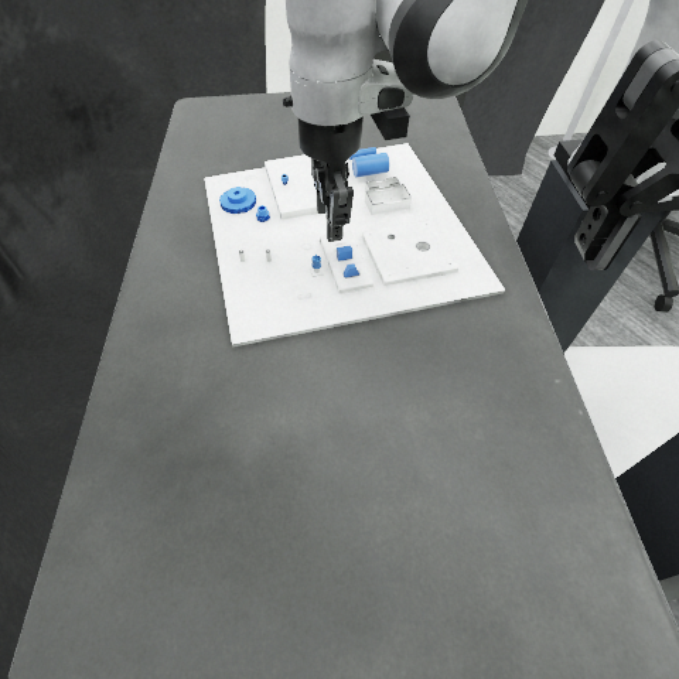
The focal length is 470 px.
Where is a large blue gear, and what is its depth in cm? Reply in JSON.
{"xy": [234, 201], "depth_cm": 78.0}
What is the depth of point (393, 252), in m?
0.70
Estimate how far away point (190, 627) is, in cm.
43.8
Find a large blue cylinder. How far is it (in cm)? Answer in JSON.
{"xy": [374, 166], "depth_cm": 80.4}
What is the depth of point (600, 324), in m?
1.53
